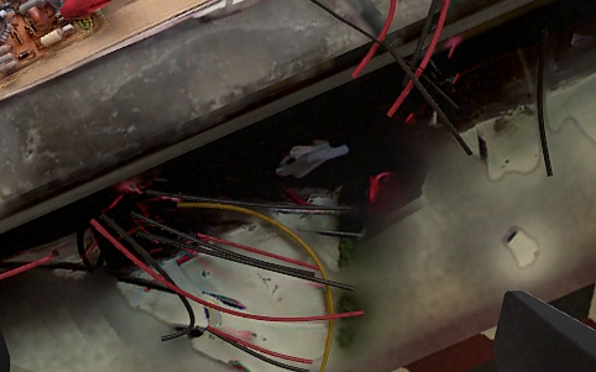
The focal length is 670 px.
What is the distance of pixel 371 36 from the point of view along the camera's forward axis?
0.42 meters

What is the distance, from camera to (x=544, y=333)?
0.334 ft

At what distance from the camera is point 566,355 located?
0.10m

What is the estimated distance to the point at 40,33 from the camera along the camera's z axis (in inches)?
16.08

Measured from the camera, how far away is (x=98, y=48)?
41.4 cm

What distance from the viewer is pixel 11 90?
0.41 metres

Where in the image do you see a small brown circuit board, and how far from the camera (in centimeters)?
(12, 1), 40.7 centimeters

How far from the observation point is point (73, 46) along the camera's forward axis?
0.41 meters

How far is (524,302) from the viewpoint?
110 mm
